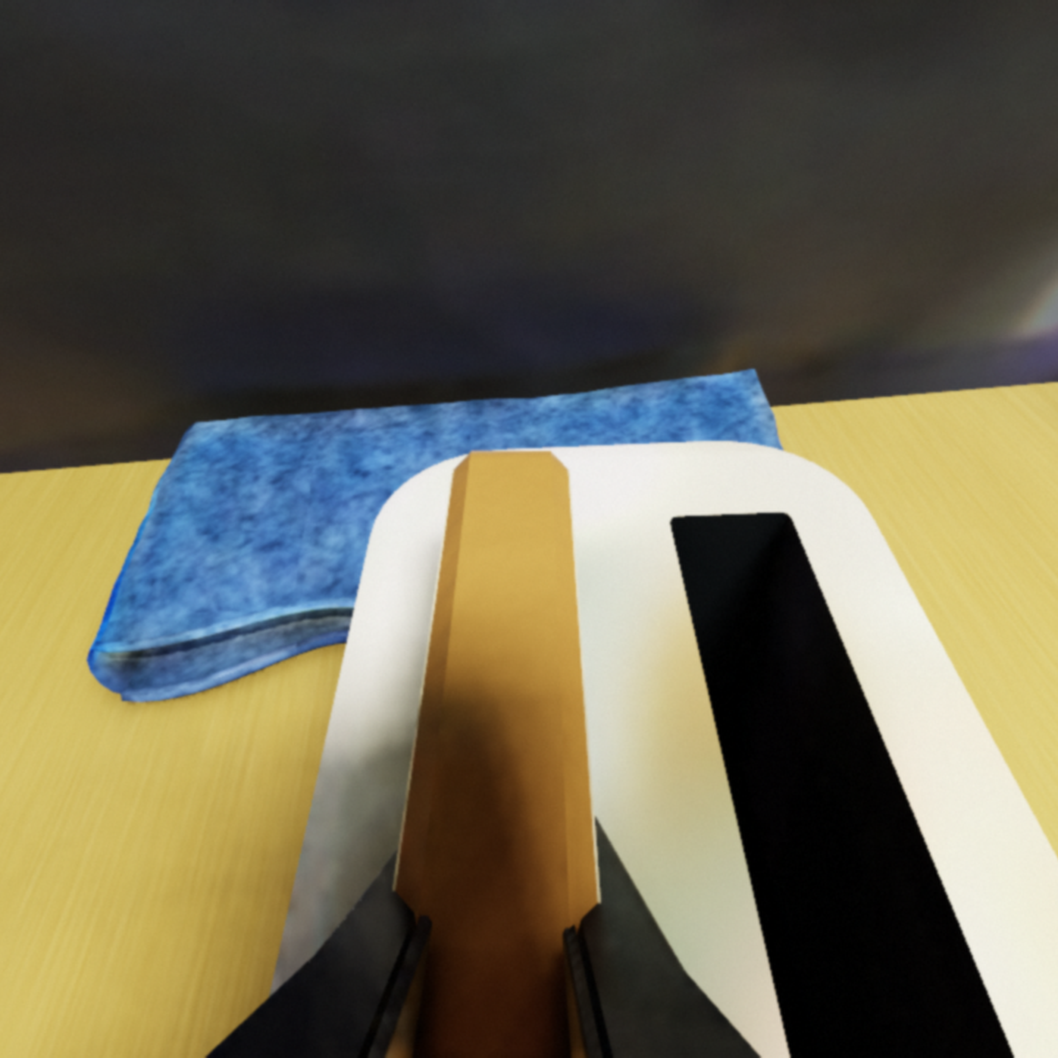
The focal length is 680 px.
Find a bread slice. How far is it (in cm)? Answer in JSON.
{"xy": [490, 964], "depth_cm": 6.0}
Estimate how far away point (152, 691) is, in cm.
32.7
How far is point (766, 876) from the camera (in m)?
0.186
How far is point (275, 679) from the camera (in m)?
0.340
